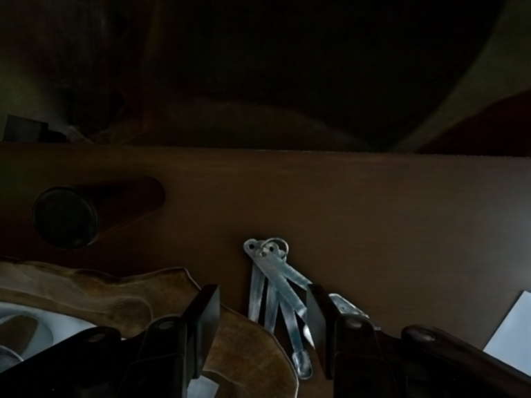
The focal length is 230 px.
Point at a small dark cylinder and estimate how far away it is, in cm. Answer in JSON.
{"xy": [66, 213], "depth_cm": 11.0}
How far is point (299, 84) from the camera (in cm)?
54.9
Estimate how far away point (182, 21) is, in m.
0.526
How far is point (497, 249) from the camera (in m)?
0.195
